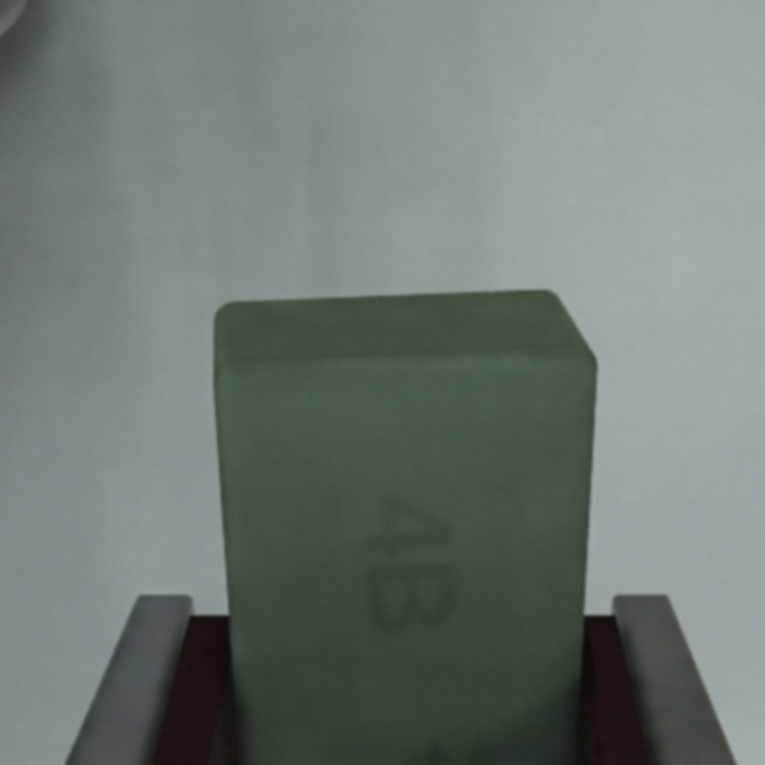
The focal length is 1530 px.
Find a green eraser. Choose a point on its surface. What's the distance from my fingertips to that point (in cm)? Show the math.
Where the fingertips would meet: at (403, 748), depth ≈ 10.1 cm
Green eraser: at (423, 692), depth ≈ 9.0 cm
Ahead = object depth - fingertip depth = 9.0 - 10.1 = -1.1 cm
Right of the fingertips ≈ 0.1 cm
Down from the fingertips ≈ -0.5 cm
Distance = √(ahead² + right² + down²) = √((-1.1)² + 0.1² + (-0.5)²) = 1.2 cm
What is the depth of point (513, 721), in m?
0.09
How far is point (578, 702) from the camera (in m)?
0.09
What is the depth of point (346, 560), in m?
0.09
